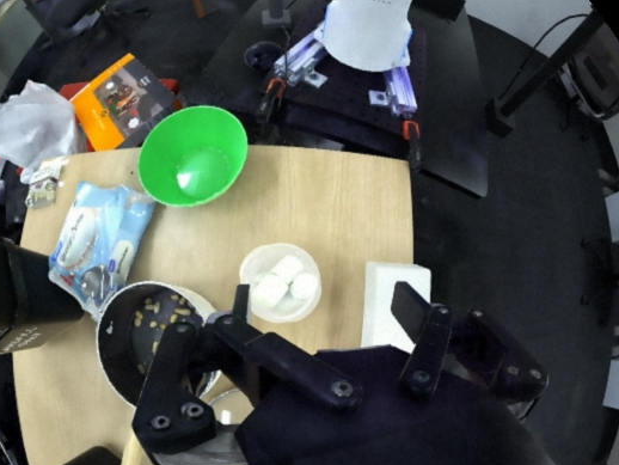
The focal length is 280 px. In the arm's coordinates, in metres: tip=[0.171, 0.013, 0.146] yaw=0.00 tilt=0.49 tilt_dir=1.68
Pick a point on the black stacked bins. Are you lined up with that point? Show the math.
Black stacked bins: pixel (42, 316)
Spot straight below the gripper: (304, 293)
Offset right in the image ~ -0.333 m
Offset up in the image ~ -0.039 m
Image right, in the arm's axes = (cos(yaw), sin(yaw)) = (cos(0.00), sin(0.00)) = (1.000, 0.000)
Image up, in the arm's axes = (-sin(yaw), cos(yaw)) = (0.000, 1.000)
Move = offset right * image right + offset up * image up = -0.333 * (1.000, 0.000) + (-0.039) * (0.000, 1.000) = (-0.333, -0.039) m
New position = tip + move = (0.171, 0.013) + (-0.333, -0.039) = (-0.162, -0.026) m
Distance to move = sqrt((-0.333)**2 + (-0.039)**2) = 0.335 m
Lined up (within 0.02 m)? 0.335 >= 0.02, so no
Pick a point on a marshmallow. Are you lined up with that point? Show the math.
Marshmallow: pixel (268, 297)
Spot straight below the gripper: (304, 293)
Offset right in the image ~ -0.041 m
Offset up in the image ~ -0.004 m
Image right, in the arm's axes = (cos(yaw), sin(yaw)) = (cos(0.00), sin(0.00)) = (1.000, 0.000)
Image up, in the arm's axes = (-sin(yaw), cos(yaw)) = (0.000, 1.000)
Move = offset right * image right + offset up * image up = -0.041 * (1.000, 0.000) + (-0.004) * (0.000, 1.000) = (-0.041, -0.004) m
New position = tip + move = (0.171, 0.013) + (-0.041, -0.004) = (0.130, 0.009) m
Distance to move = sqrt((-0.041)**2 + (-0.004)**2) = 0.041 m
Lined up (within 0.02 m)? 0.041 >= 0.02, so no
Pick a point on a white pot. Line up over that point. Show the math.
White pot: pixel (114, 352)
Spot straight below the gripper: (304, 293)
Offset right in the image ~ -0.257 m
Offset up in the image ~ -0.085 m
Image right, in the arm's axes = (cos(yaw), sin(yaw)) = (cos(0.00), sin(0.00)) = (1.000, 0.000)
Image up, in the arm's axes = (-sin(yaw), cos(yaw)) = (0.000, 1.000)
Move = offset right * image right + offset up * image up = -0.257 * (1.000, 0.000) + (-0.085) * (0.000, 1.000) = (-0.257, -0.085) m
New position = tip + move = (0.171, 0.013) + (-0.257, -0.085) = (-0.086, -0.072) m
Distance to move = sqrt((-0.257)**2 + (-0.085)**2) = 0.271 m
Already lined up (within 0.02 m)? 0.271 >= 0.02, so no
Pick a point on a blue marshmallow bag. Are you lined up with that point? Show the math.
Blue marshmallow bag: pixel (81, 256)
Spot straight below the gripper: (304, 293)
Offset right in the image ~ -0.294 m
Offset up in the image ~ 0.044 m
Image right, in the arm's axes = (cos(yaw), sin(yaw)) = (cos(0.00), sin(0.00)) = (1.000, 0.000)
Image up, in the arm's axes = (-sin(yaw), cos(yaw)) = (0.000, 1.000)
Move = offset right * image right + offset up * image up = -0.294 * (1.000, 0.000) + 0.044 * (0.000, 1.000) = (-0.294, 0.044) m
New position = tip + move = (0.171, 0.013) + (-0.294, 0.044) = (-0.123, 0.057) m
Distance to move = sqrt((-0.294)**2 + 0.044**2) = 0.297 m
Lined up (within 0.02 m)? 0.297 >= 0.02, so no
